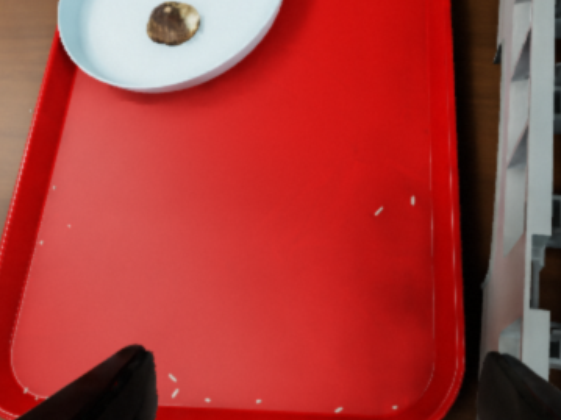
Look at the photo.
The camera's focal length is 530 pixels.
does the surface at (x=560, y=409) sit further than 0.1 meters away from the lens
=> No.
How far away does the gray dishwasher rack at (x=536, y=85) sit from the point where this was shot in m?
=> 0.229 meters.
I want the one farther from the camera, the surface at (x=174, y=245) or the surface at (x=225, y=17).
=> The surface at (x=225, y=17).
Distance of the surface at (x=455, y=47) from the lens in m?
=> 0.364 meters.
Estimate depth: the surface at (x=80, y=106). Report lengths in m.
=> 0.419 meters.
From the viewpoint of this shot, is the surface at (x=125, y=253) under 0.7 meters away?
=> Yes.
